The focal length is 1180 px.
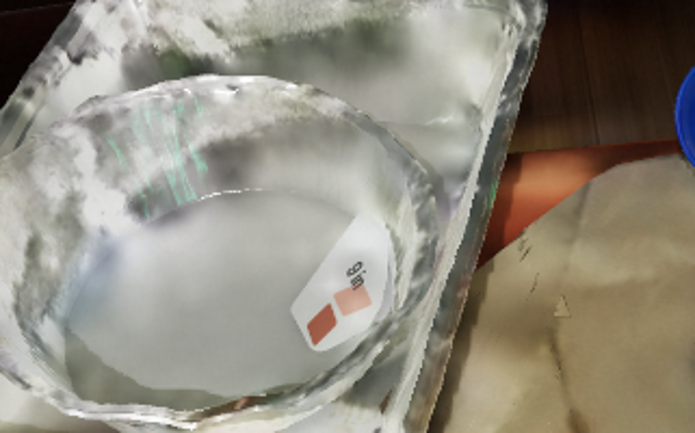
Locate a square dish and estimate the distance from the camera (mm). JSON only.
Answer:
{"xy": [252, 338], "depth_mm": 566}

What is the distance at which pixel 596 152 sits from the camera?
24.63 inches

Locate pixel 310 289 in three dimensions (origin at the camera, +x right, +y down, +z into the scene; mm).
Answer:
(-18, 35, 576)

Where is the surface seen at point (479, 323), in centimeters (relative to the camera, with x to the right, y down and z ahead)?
(6.2, 5.0, 55.2)

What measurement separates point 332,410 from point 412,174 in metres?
0.119

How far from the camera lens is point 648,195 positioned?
59.2cm

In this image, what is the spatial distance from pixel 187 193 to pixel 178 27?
0.111 meters

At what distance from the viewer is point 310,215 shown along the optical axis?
0.620 metres

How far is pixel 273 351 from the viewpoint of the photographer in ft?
1.829

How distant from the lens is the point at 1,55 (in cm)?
162.2

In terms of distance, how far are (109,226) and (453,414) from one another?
21.7cm

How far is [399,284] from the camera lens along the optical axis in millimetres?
554

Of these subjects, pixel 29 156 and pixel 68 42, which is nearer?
pixel 29 156

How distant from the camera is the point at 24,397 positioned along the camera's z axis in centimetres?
56.6

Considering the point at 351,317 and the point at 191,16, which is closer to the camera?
the point at 351,317

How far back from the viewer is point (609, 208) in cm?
59.1

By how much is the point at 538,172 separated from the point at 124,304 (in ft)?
0.736

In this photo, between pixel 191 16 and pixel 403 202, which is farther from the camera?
pixel 191 16
